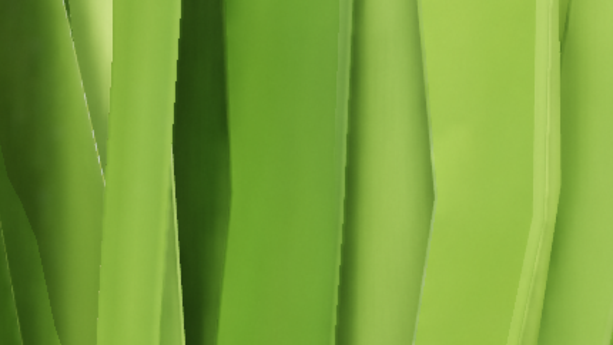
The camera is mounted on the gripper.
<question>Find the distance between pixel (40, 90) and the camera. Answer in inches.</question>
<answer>2.5in</answer>
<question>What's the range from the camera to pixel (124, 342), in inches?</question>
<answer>2.4in</answer>
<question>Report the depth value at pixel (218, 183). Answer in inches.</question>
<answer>2.5in</answer>
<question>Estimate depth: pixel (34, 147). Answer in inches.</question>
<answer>2.6in</answer>
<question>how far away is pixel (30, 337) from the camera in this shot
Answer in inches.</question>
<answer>2.8in</answer>
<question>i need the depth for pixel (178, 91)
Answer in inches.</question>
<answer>2.5in</answer>
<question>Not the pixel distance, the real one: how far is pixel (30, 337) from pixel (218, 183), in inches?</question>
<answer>0.7in</answer>
